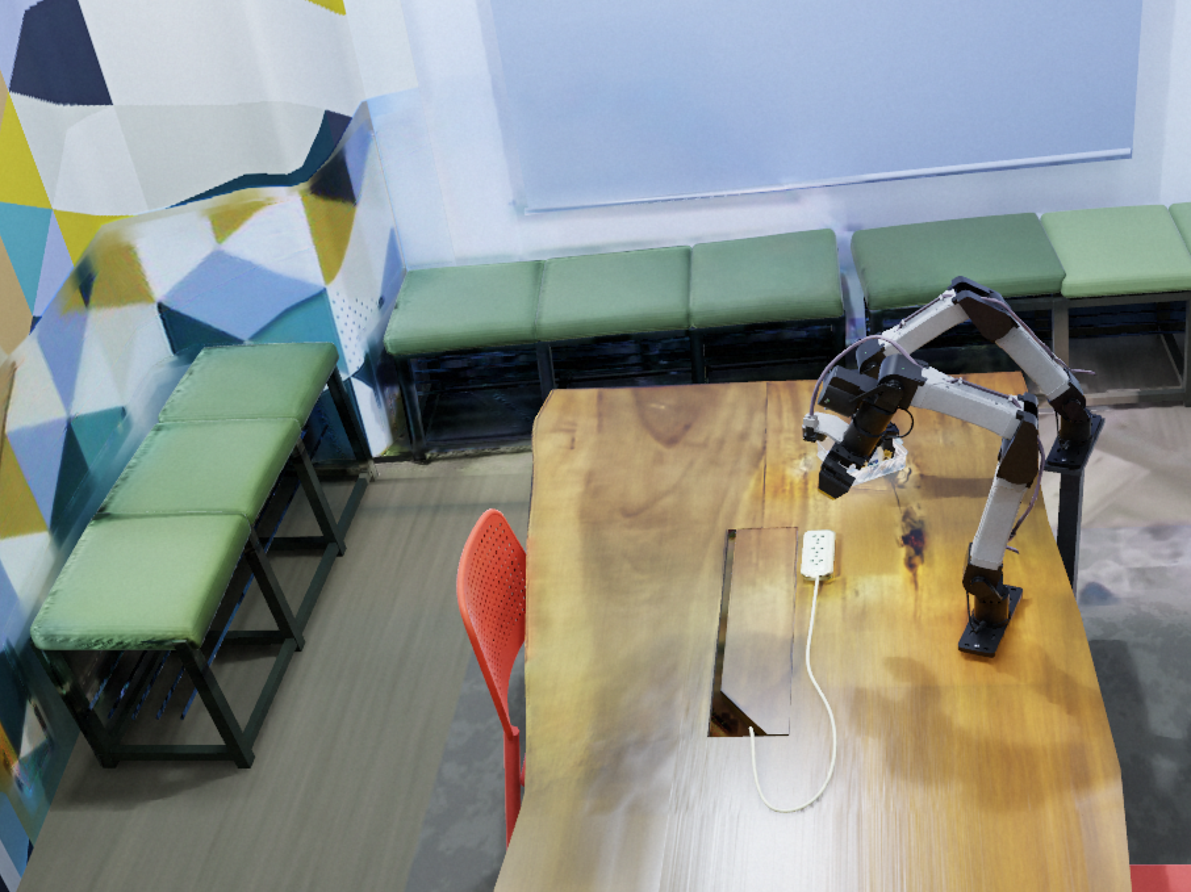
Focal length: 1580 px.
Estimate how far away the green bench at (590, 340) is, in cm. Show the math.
Physical span ~ 135.9 cm
Edge pixels: (395, 368), (843, 304)
Apparent span = sqrt((843 - 395)**2 + (368 - 304)**2) = 453 px
Depth = focal length * physical span / apparent span = 1580 * 135.9 / 453 = 474.0 cm
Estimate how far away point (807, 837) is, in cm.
257.0
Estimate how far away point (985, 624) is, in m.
2.884
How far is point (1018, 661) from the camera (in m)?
2.840
